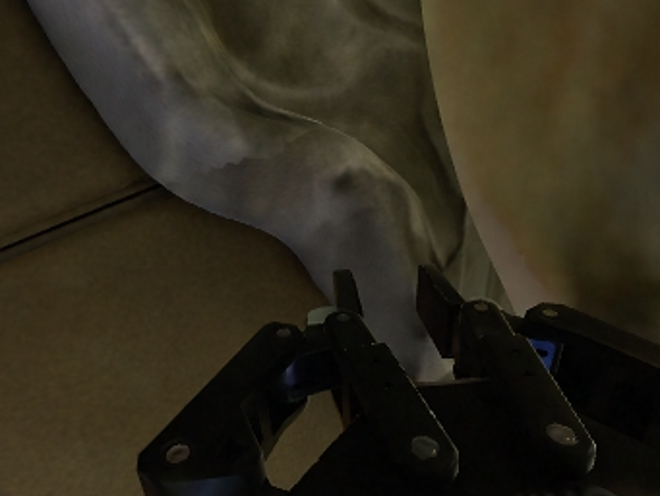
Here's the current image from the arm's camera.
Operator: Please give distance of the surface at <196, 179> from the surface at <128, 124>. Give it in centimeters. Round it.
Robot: Roughly 4 cm.
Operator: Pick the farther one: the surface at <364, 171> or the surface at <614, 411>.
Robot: The surface at <364, 171>.
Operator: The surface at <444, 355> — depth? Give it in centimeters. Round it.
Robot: Roughly 14 cm.
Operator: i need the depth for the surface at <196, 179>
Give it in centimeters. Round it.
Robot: Roughly 23 cm.
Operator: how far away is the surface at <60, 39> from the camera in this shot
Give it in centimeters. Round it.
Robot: Roughly 21 cm.
